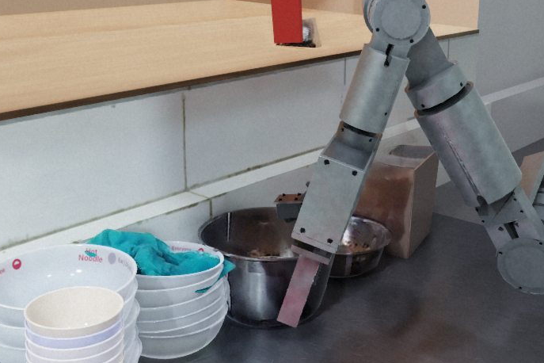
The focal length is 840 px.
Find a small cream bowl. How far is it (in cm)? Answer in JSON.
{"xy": [46, 319], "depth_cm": 84.0}
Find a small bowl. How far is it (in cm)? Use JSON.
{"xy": [105, 345], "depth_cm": 80.1}
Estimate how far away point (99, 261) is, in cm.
104.3
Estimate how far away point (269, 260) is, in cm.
113.1
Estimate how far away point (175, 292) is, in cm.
104.4
